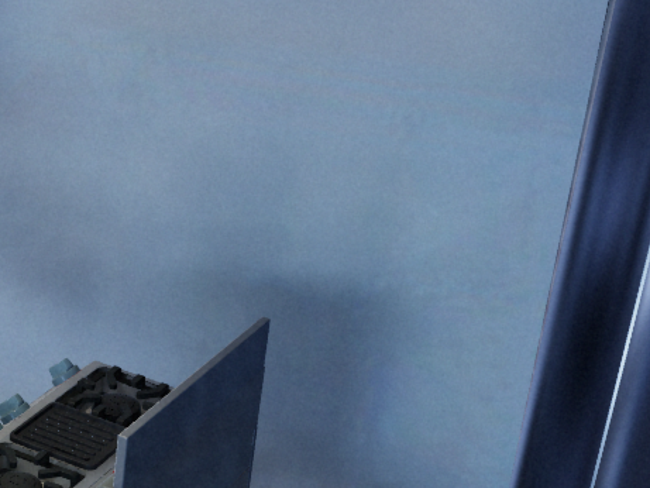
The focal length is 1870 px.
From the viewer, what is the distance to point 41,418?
230.2 centimetres

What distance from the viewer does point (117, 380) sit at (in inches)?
95.67

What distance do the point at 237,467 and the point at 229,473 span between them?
0.024m

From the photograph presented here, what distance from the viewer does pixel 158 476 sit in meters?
2.121

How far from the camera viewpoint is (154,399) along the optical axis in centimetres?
241.7

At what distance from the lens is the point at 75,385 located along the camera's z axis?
94.11 inches

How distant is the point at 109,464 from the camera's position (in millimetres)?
2231

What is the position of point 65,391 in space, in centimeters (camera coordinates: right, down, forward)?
(-32.9, 18.7, 237.2)

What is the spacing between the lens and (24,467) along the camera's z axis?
2239 mm

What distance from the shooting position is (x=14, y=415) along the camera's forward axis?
91.38 inches

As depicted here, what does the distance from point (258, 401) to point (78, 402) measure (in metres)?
0.226

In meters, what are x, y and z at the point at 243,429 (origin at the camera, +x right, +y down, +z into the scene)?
(-0.102, 0.231, 2.330)

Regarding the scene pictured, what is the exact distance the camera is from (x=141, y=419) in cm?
205.0

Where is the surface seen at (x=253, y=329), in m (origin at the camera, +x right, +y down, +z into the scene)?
(-0.087, 0.104, 2.275)

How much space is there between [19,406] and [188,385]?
11.83 inches
